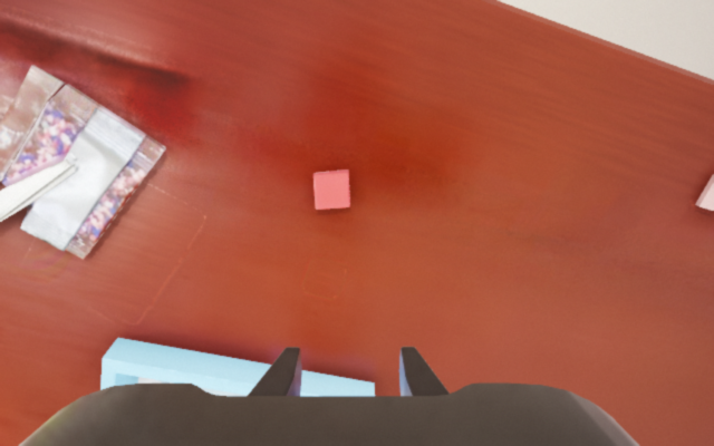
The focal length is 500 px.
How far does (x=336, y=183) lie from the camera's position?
0.756 ft

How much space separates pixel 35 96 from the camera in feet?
0.708

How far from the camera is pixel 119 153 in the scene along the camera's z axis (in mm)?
222

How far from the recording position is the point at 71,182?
227mm

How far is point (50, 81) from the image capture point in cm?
21.4

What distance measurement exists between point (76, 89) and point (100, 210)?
0.178ft

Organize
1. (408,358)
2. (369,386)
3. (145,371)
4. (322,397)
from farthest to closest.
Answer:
1. (369,386)
2. (145,371)
3. (408,358)
4. (322,397)

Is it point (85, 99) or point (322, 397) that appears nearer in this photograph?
point (322, 397)

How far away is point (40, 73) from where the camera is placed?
0.696ft

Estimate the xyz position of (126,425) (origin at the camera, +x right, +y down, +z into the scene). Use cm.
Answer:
(-1.4, 1.3, 3.1)

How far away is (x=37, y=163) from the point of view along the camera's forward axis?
225 millimetres

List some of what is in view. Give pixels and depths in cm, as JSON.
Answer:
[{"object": "red square block", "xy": [329, 185], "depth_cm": 23.1}, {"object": "green handled scissors", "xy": [18, 191], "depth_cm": 22.4}, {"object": "silver striped bead packet", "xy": [56, 221], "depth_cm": 23.3}]

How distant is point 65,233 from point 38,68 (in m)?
0.074

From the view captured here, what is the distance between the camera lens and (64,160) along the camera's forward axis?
22.3 centimetres

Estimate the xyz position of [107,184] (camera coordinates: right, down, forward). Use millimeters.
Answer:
(-113, -17, 227)

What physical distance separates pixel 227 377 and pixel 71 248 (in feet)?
0.318

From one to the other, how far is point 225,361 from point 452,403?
0.812ft

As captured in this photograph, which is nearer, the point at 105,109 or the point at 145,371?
the point at 105,109
